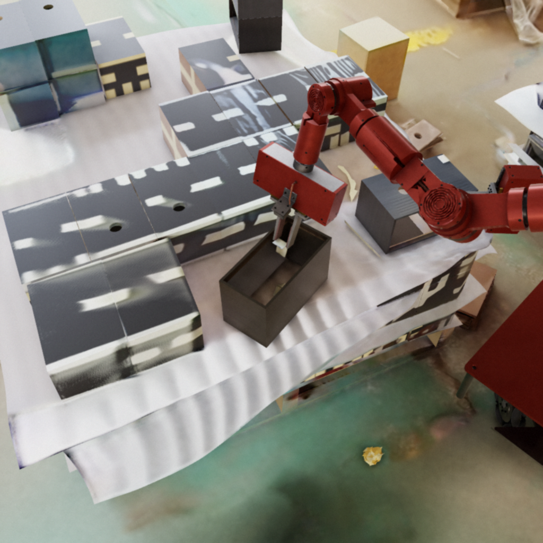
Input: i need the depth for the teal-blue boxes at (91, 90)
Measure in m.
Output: 1.67 metres
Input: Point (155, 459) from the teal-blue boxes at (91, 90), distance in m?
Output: 1.01 metres
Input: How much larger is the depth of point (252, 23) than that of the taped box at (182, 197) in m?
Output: 0.48 metres
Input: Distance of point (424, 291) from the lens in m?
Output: 1.47 metres
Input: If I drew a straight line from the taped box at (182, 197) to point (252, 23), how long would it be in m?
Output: 0.76 metres
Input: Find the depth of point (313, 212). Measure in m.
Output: 1.09 metres
